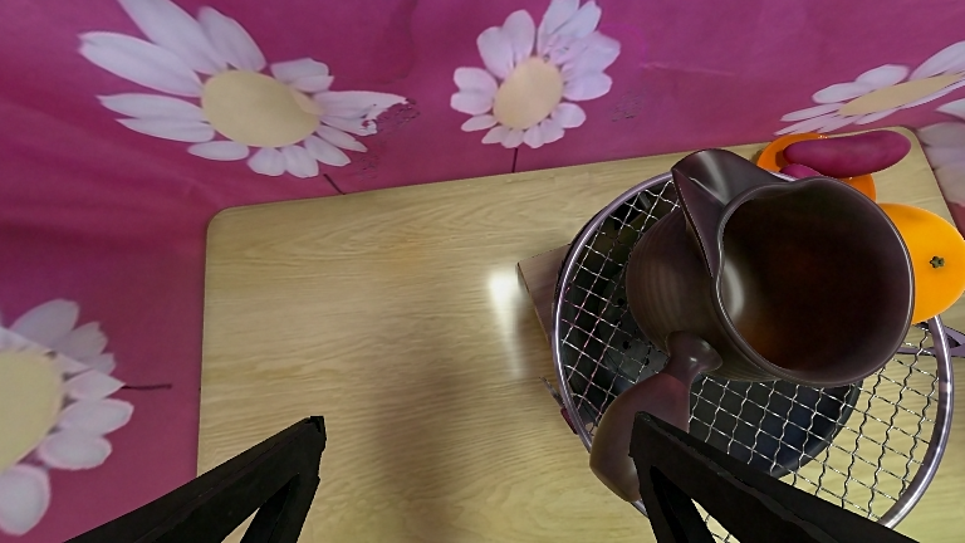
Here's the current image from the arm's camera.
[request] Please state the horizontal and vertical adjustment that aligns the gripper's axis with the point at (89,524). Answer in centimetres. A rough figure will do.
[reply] 33 left, 21 down
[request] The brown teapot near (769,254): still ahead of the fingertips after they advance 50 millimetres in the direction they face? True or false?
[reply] true
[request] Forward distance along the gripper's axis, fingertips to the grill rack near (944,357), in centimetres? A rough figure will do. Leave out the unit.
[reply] 10
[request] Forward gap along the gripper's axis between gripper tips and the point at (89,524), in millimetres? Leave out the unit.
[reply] 115
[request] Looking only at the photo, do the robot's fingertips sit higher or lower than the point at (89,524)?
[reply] higher
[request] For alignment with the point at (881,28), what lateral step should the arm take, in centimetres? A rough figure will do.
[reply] 31 right
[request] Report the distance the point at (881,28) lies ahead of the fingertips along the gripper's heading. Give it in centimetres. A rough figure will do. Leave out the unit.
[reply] 20
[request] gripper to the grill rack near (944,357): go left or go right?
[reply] right
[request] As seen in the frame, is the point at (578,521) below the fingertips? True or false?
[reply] true
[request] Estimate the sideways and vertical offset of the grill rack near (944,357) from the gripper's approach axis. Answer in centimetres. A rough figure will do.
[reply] 31 right, 4 down
